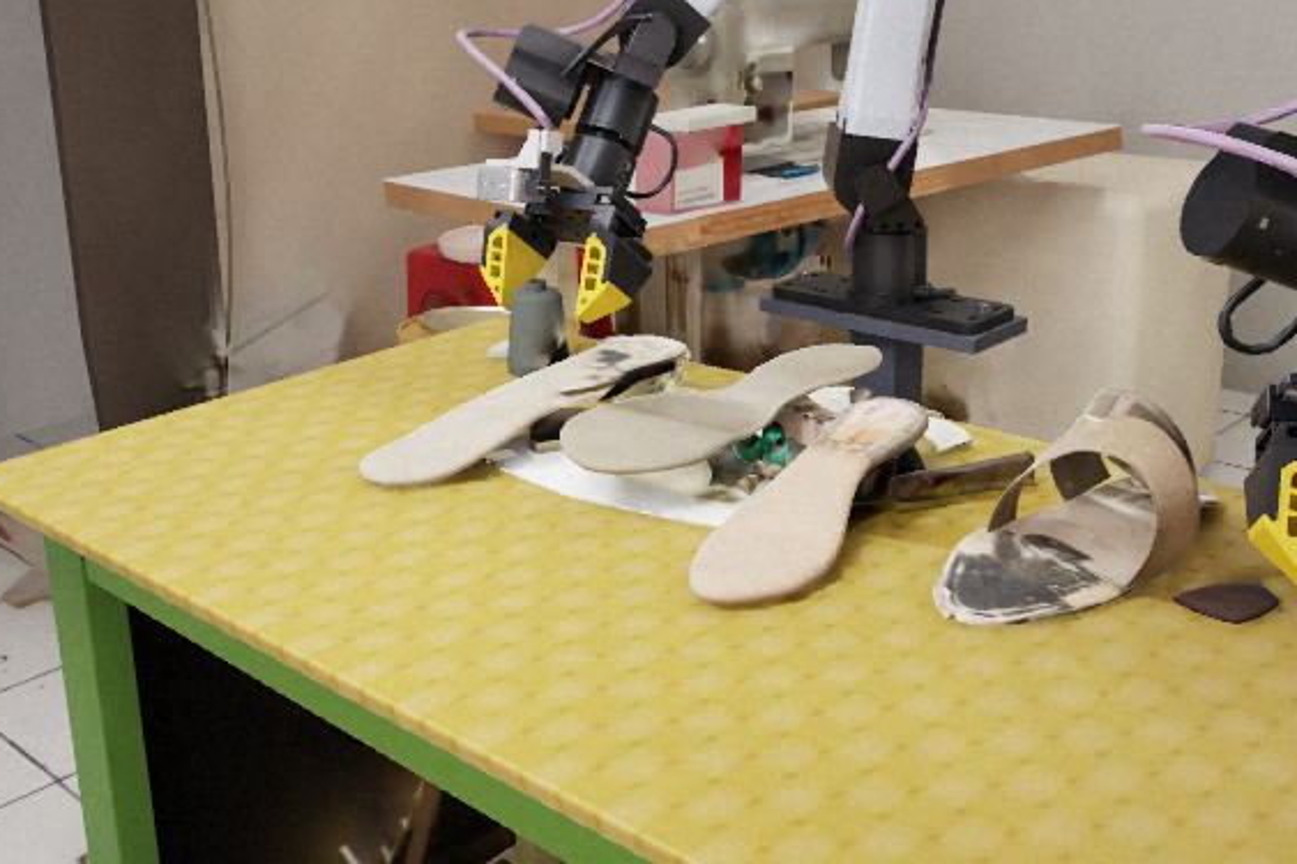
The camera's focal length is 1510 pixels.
Prompt: Estimate the beige sandal at (1026, 581)'s real width, not how big it looks in the image. (Unit: centimetres) Digits only.
Response: 8.1

Prompt: In this picture, how far from the camera is the beige sandal at (1026, 581), in centimetres? Digits only.
Response: 78.1

Prompt: Give me the range from the camera to the dark maroon scrap at (1217, 597). (Unit: centimetres) Digits only.
Response: 76.5

